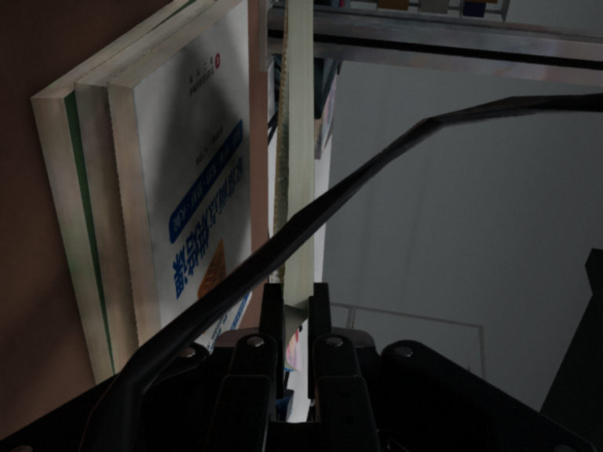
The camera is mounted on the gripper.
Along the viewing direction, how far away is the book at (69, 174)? 26 centimetres
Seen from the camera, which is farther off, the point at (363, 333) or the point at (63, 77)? The point at (63, 77)
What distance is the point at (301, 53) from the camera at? 23 centimetres
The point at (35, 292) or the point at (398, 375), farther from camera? The point at (35, 292)
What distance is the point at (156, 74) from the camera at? 25 centimetres
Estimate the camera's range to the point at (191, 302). 34 centimetres
